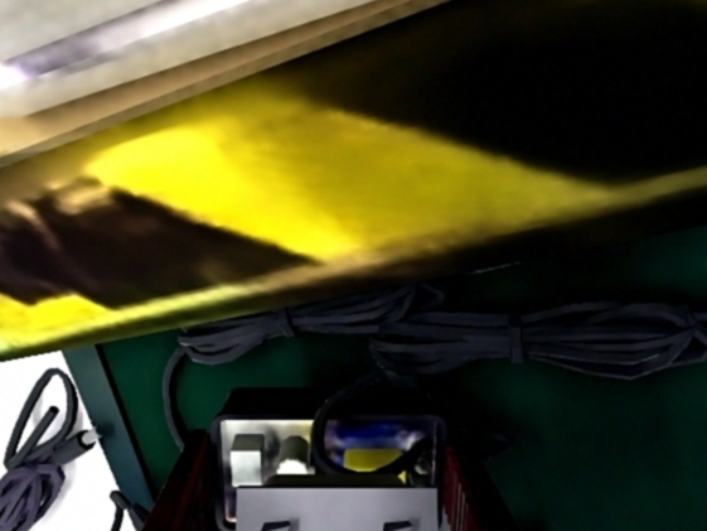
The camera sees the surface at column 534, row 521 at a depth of 21.3 cm.
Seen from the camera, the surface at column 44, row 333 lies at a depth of 20.3 cm.
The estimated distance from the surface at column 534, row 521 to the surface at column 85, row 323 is 17.8 cm.
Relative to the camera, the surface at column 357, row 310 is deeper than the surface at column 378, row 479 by 10.1 cm.
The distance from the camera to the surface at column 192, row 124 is 14.4 cm.
